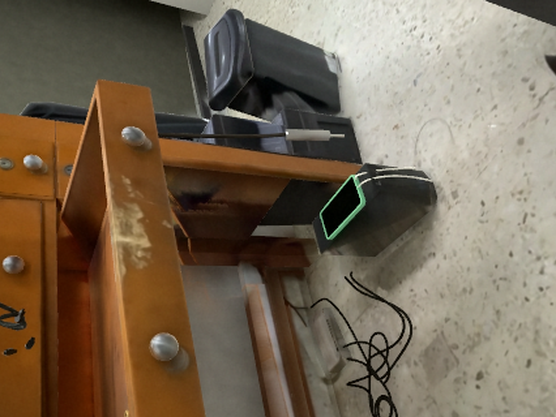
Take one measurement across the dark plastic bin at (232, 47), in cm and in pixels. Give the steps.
Actual span ≈ 23.2 cm
Opposite edges: (268, 26), (275, 118)
Span in pixels = √((275 - 268)² + (118 - 26)²) = 92 px
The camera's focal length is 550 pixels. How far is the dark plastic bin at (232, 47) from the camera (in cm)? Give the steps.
Distance = focal length · actual span / span in pixels = 550 · 23.2 / 92 = 138.7 cm
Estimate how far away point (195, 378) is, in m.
0.578
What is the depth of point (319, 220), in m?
1.318
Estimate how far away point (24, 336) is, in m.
0.794
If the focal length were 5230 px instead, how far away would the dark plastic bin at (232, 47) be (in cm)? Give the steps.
Distance = focal length · actual span / span in pixels = 5230 · 23.2 / 92 = 1318.9 cm
